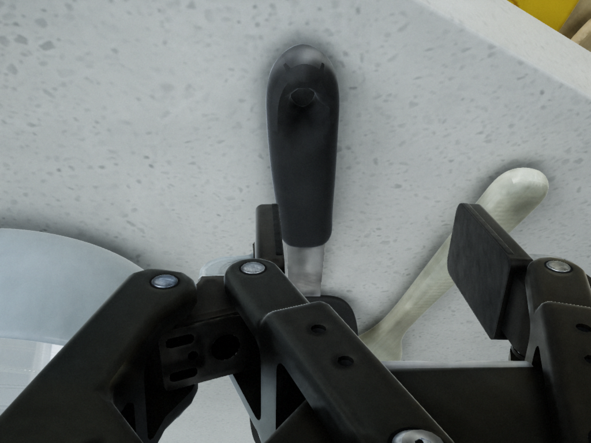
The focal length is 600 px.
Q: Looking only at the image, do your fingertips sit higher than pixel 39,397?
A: Yes.
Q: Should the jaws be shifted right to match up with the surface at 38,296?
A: no
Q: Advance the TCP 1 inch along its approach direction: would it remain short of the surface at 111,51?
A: yes
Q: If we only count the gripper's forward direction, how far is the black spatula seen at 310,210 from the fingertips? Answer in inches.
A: That'd be 3.3 inches.
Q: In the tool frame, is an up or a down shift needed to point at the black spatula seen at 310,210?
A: To aim directly at the black spatula seen at 310,210, the end effector must shift, in its own frame, down.
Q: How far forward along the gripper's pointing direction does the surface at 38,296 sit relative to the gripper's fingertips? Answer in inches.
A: Approximately 2.7 inches.
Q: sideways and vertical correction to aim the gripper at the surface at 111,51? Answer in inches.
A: 3.2 inches to the left and 1.7 inches up should do it.
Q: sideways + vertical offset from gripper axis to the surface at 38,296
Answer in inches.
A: In the gripper frame, pointing the fingers straight at the surface at 38,296 calls for a shift of 4.9 inches to the left and 2.2 inches down.
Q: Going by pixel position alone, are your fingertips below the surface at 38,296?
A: No.
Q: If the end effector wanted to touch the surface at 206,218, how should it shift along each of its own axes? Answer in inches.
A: The TCP reaches the surface at 206,218 after a tool-frame translation of 2.2 inches to the left, 1.7 inches down and 4.6 inches forward.
